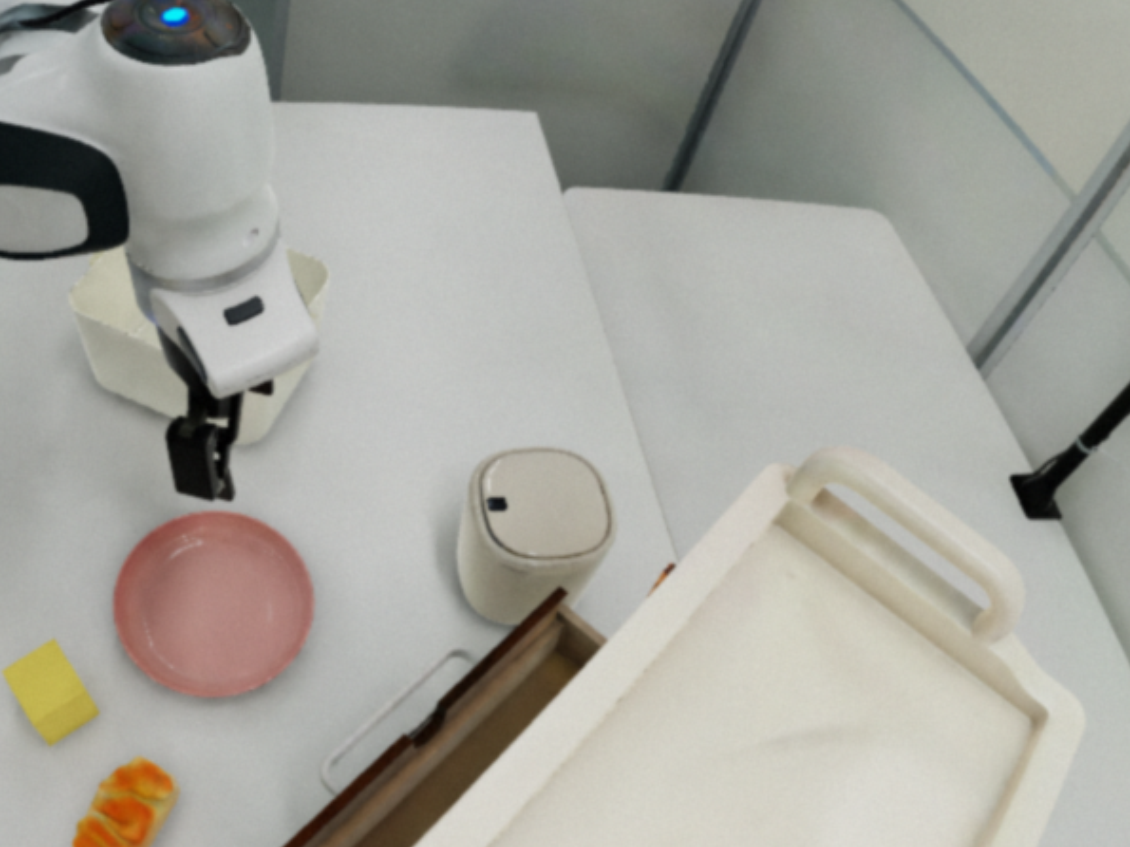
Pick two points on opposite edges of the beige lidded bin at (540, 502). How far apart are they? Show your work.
Real span ≈ 14.9 cm
Edges: (460, 535), (615, 535)
Span in the image = 615 - 460 = 155 px
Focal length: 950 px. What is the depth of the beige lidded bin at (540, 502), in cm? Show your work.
Distance from the camera = focal length × real span / span in the image = 950 × 14.9 / 155 = 91.3 cm
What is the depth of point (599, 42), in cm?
195.3
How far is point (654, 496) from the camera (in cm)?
108.6
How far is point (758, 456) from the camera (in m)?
1.174
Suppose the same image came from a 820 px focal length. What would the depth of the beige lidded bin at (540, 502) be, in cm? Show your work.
Distance from the camera = focal length × real span / span in the image = 820 × 14.9 / 155 = 78.8 cm
